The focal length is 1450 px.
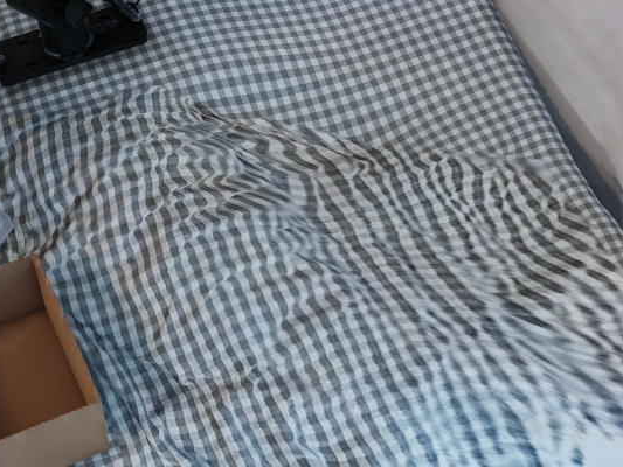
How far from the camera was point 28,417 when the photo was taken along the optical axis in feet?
5.45

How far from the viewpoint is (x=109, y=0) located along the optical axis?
1.91 meters

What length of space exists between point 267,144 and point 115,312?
0.31m

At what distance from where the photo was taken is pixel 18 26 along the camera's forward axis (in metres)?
1.91

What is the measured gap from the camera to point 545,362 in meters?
1.64

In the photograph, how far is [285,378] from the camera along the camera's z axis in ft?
5.37

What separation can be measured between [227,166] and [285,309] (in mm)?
234

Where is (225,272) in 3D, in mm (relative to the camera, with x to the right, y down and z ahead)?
(-101, 46, 1693)

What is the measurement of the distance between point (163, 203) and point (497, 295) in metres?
0.41

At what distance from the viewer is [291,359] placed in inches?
64.61

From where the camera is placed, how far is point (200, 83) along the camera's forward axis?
1.86 meters

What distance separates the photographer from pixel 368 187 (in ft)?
6.07

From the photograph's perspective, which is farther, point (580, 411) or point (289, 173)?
point (289, 173)

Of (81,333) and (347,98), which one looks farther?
(347,98)

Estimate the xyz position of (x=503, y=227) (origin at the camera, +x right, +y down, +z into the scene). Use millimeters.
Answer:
(238, -8, 1802)

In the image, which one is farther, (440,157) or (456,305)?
(440,157)

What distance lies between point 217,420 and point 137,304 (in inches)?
7.38

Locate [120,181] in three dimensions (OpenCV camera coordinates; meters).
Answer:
(-0.231, -0.063, 1.758)

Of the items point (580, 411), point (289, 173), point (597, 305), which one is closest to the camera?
point (580, 411)

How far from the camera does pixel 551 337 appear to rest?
5.483ft

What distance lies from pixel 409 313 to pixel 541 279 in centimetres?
18.1

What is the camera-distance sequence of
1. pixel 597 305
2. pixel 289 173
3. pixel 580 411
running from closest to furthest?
pixel 580 411 < pixel 597 305 < pixel 289 173

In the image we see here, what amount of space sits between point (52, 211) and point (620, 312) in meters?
0.69
